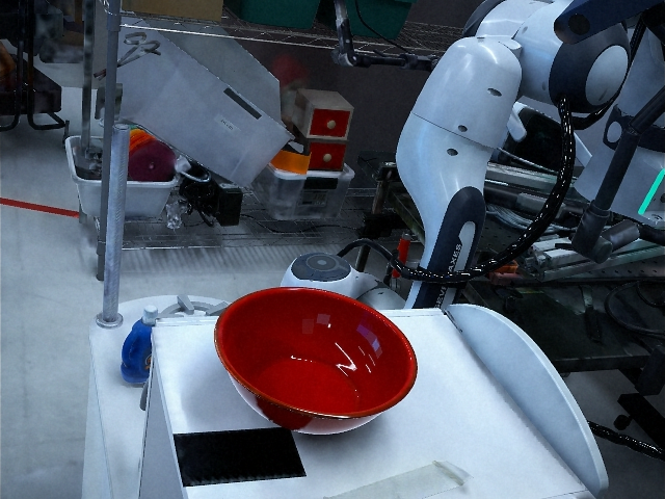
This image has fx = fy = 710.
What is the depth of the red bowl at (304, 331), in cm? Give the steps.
Physical size ≈ 15.4 cm
Edge pixels: (220, 360), (416, 360)
Size in the image = 416 − 220 = 196 px
Distance from the camera = focal length × physical size ÷ size in the image = 710 × 15.4 ÷ 196 = 55.8 cm
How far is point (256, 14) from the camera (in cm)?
189.8
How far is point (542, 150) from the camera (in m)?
1.33
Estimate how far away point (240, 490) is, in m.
0.48
